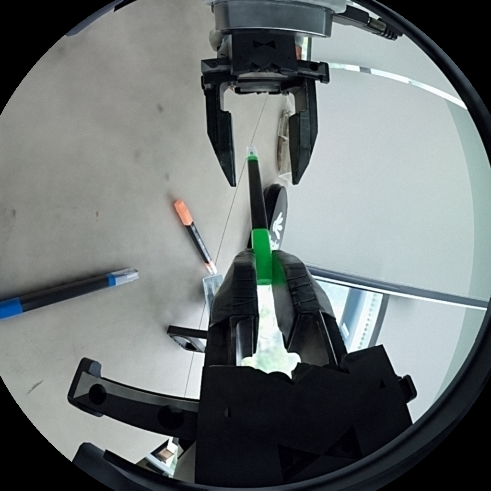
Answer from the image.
(1) How far are the pincers' tips from the black green pen at [257, 215]?
1) 3cm
2) 5cm
Solution: 1
(2) How far off is the orange-capped pen at [190, 224] from whoever took this picture?
1) 15cm
2) 23cm
3) 34cm
4) 10cm
Solution: 2
(3) Within 5cm, is the end effector aimed at the orange-capped pen at [190, 224]?
1) Yes
2) No
Solution: 2
